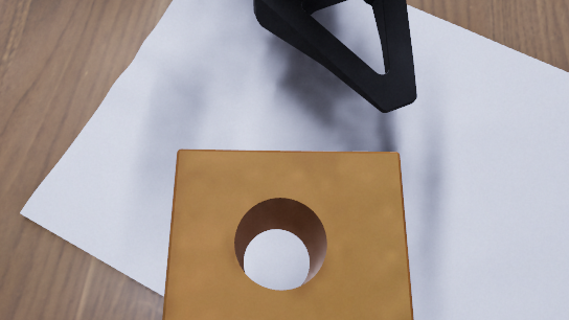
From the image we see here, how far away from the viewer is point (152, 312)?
0.644ft

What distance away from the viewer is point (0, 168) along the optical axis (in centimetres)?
21.8

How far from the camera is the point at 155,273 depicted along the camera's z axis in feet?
0.657

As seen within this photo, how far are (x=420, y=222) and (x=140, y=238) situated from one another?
0.473 ft

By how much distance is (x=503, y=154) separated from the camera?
23.0 centimetres

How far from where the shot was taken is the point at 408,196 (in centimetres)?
22.1

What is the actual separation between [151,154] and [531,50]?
0.230 metres

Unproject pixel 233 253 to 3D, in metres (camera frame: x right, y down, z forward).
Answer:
(-0.011, 0.021, 0.090)

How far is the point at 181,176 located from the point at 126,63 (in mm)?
175

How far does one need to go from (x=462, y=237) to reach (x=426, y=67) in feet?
0.328

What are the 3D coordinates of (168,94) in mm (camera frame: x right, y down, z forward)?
(-66, -36, 236)

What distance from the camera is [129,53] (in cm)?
24.6

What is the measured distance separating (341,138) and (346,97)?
26 millimetres

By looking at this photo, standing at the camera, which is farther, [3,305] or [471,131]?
[471,131]

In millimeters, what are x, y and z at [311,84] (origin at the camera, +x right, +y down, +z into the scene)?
(15, -43, 241)

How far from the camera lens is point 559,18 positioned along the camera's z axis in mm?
266

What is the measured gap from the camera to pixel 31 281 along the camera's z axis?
0.199m

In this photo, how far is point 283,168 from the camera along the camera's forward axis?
0.319ft

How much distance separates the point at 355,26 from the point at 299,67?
0.145 feet
